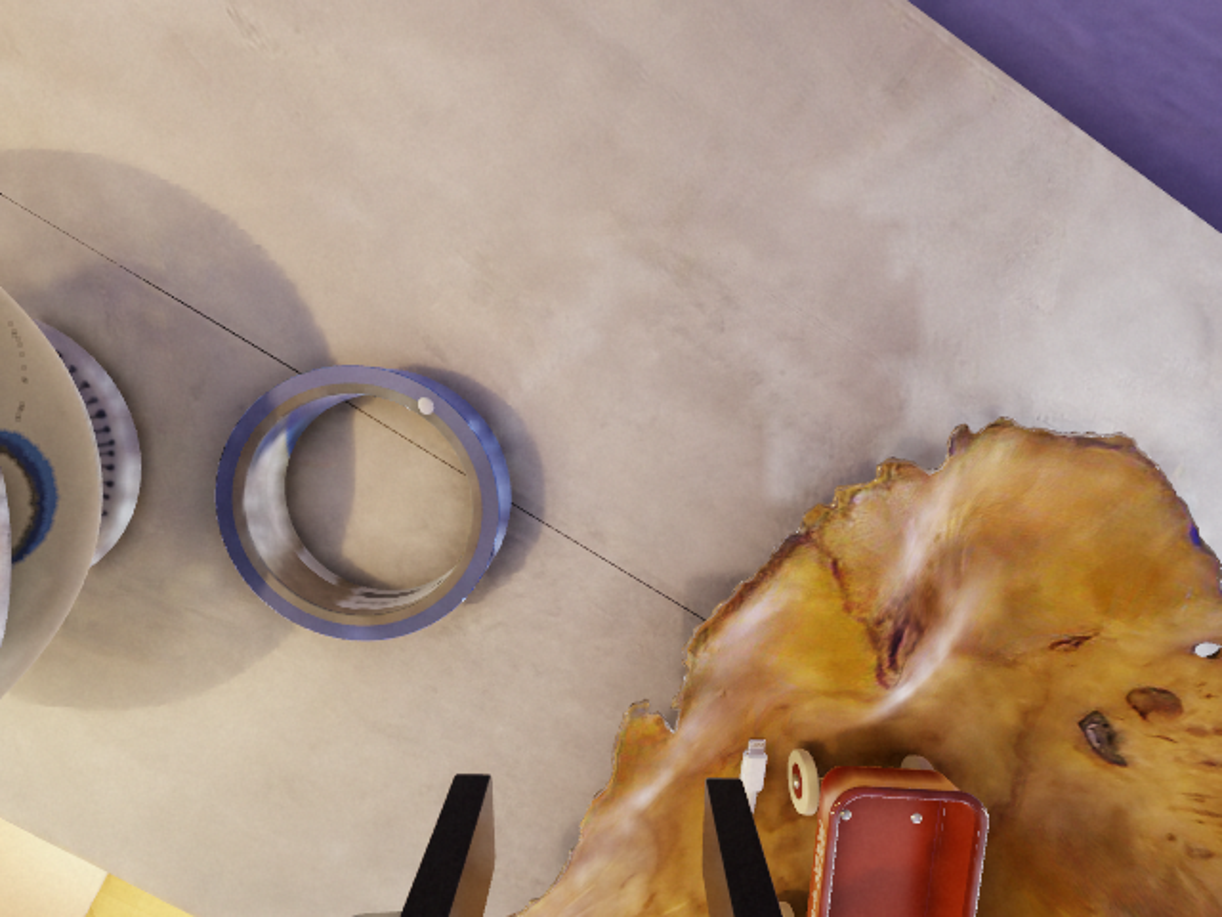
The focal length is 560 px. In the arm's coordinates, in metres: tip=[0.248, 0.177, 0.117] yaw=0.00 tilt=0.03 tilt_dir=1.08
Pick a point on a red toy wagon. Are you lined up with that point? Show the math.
Red toy wagon: pixel (905, 845)
Going straight down, the gripper lands at: (600, 607)
Error right in the image ≈ 0.106 m
Error up in the image ≈ -0.072 m
Image right, in the arm's axes = (cos(yaw), sin(yaw)) = (cos(0.00), sin(0.00)) = (1.000, 0.000)
Image up, in the arm's axes = (-sin(yaw), cos(yaw)) = (0.000, 1.000)
Move = error right × image right + error up × image up = 0.106 × (1.000, 0.000) + (-0.072) × (0.000, 1.000) = (0.106, -0.072) m
Goal = tip + move = (0.248, 0.177) + (0.106, -0.072) = (0.354, 0.105) m
Distance to move = √(0.106² + (-0.072)²) = 0.128 m
Lined up (within 0.02 m)? 0.128 ≥ 0.02, so no
